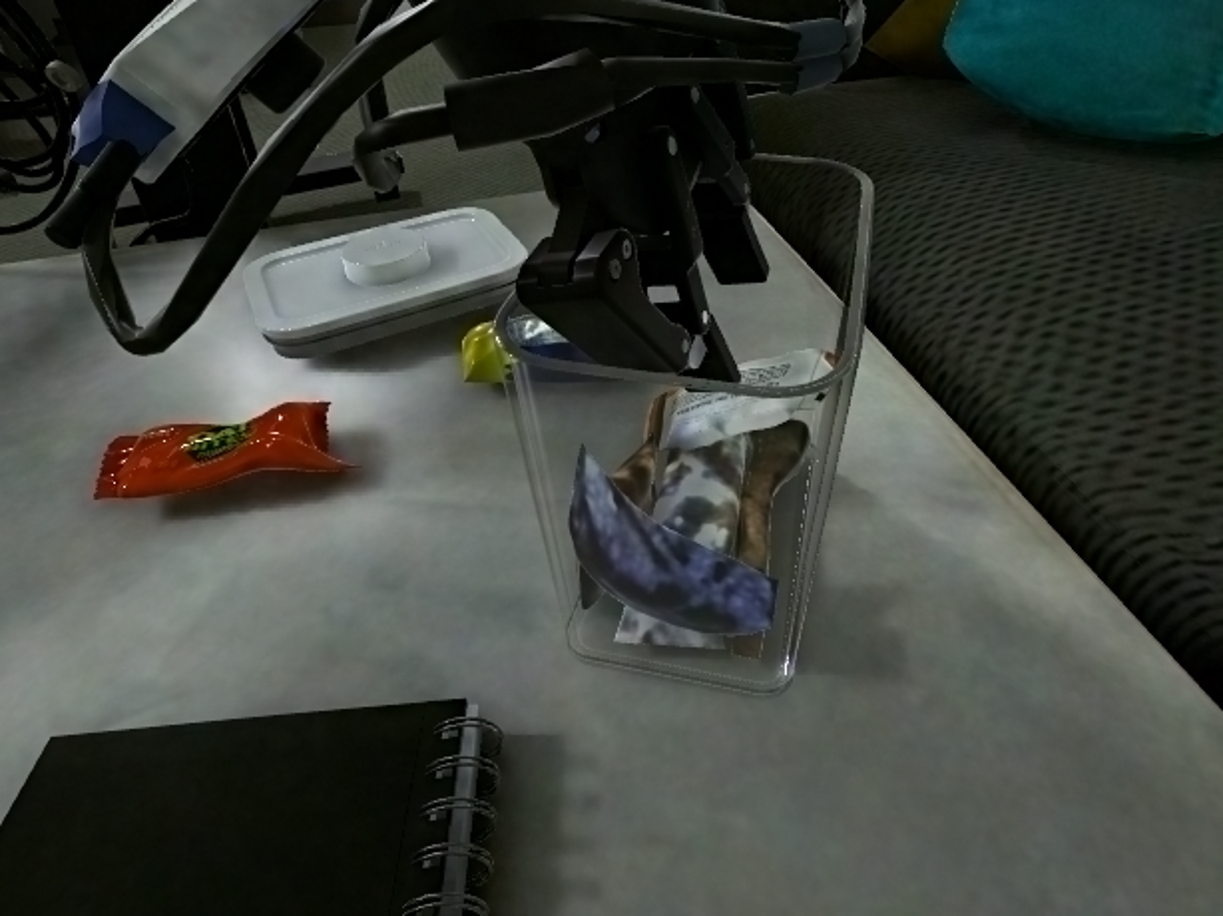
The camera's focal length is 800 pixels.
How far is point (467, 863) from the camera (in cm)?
24.3
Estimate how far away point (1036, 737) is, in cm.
28.1
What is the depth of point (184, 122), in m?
0.182
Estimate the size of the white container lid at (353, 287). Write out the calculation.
Physical size ~ 15.9 cm
Endpoints: (253, 316), (518, 241)
Size in pixels = sqrt((518 - 253)**2 + (316 - 241)**2) = 275 px
